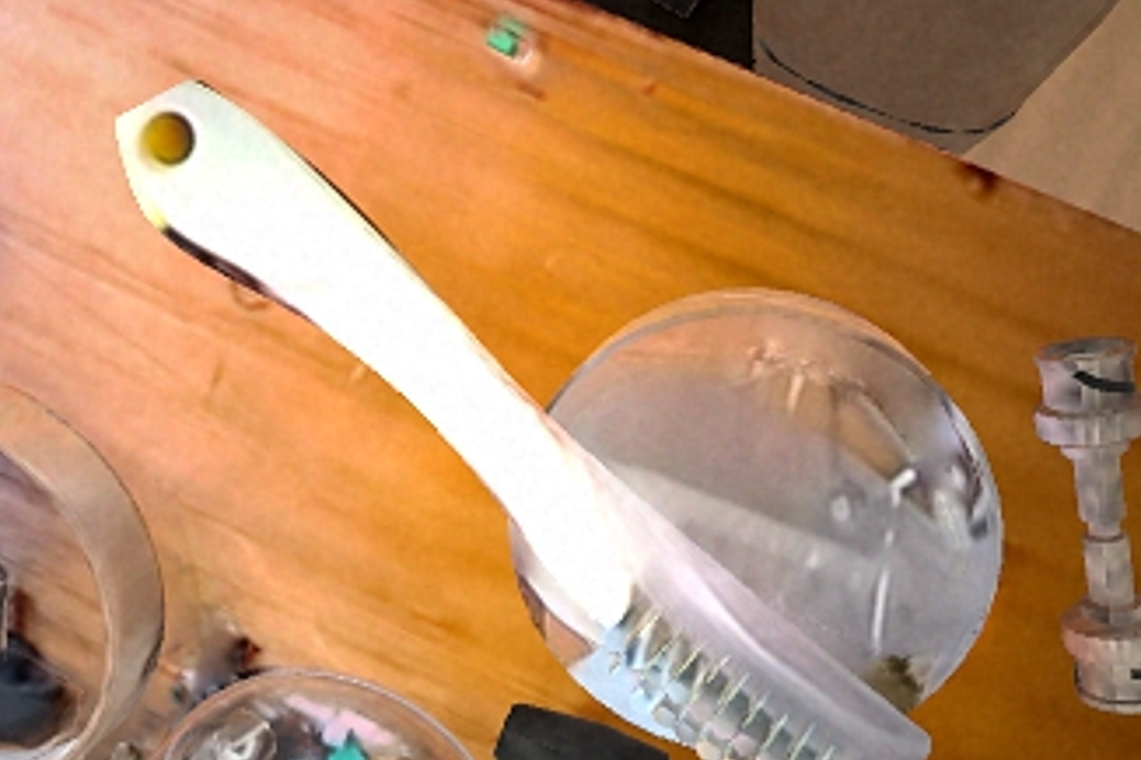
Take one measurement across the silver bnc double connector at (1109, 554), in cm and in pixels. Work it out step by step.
True span ≈ 5.6 cm
Edges: (1082, 336), (1129, 713)
Span in pixels = sqrt((1129 - 1082)^2 + (713 - 336)^2) = 380 px
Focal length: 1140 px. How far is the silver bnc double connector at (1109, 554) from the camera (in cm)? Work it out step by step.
Distance = focal length * true span / span in pixels = 1140 * 5.6 / 380 = 16.8 cm
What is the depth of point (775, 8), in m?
0.31
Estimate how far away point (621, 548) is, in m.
0.16
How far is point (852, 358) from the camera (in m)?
0.17
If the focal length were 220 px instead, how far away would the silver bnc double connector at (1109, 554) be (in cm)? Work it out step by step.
Distance = focal length * true span / span in pixels = 220 * 5.6 / 380 = 3.2 cm
